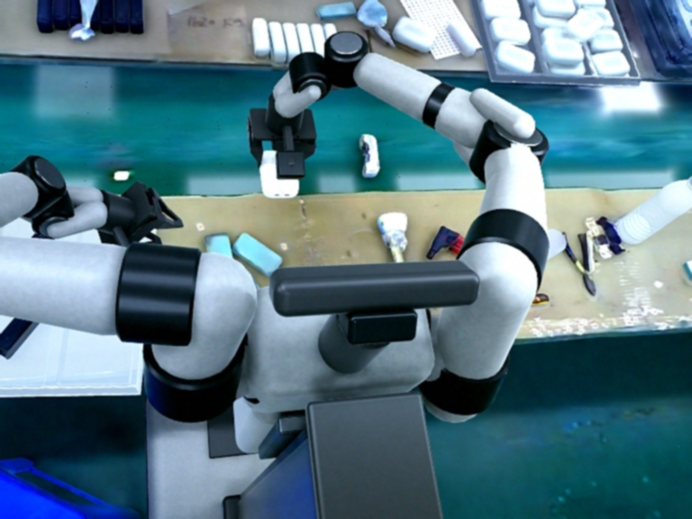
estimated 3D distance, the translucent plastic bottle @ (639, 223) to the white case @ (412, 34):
0.62 m.
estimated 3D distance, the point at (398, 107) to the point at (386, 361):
0.42 m.
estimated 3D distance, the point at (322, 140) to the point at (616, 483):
1.37 m.
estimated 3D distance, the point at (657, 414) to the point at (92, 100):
1.83 m.
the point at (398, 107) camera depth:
0.94 m.
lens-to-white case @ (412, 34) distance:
1.45 m.
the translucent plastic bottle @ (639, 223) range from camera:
1.33 m.
